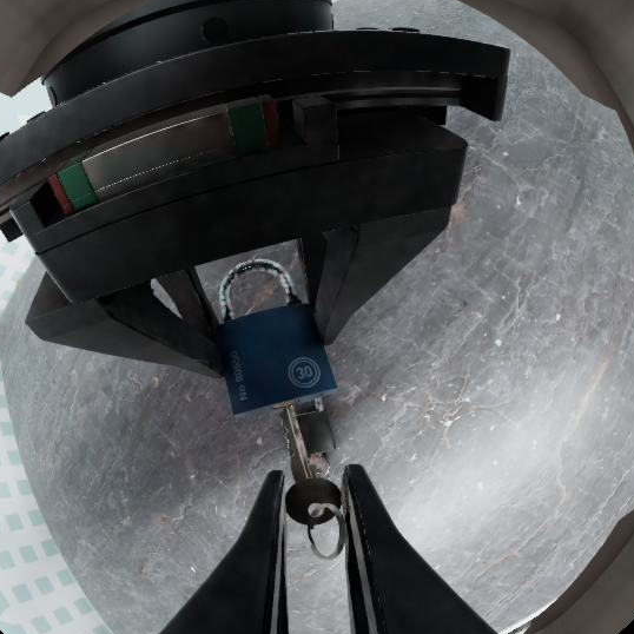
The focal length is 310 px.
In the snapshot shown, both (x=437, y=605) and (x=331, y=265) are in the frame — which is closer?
(x=437, y=605)

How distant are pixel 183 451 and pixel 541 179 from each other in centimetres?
38.1

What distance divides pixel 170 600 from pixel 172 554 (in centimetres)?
7.7

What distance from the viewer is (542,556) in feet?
0.487

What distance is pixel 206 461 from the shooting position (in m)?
0.231

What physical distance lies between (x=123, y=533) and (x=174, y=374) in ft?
0.690

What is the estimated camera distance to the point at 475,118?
0.219m

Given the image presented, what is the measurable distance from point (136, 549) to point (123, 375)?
0.198 metres

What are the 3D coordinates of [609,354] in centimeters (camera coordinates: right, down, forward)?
(22.1, 3.2, 16.3)

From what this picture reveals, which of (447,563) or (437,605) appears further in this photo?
(447,563)

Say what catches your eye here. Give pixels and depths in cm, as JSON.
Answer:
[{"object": "blue padlock", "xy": [269, 361], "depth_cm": 10.4}, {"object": "key", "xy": [309, 483], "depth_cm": 9.3}]

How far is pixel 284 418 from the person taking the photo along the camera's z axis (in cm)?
9.9

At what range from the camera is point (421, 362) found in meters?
0.203

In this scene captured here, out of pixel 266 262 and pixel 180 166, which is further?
pixel 266 262

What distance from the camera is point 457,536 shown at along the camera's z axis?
0.567 feet

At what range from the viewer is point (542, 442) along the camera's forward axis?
169 mm

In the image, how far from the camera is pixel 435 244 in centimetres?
21.3

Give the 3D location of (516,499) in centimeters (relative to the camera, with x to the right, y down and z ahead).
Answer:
(14.2, 13.2, 16.7)
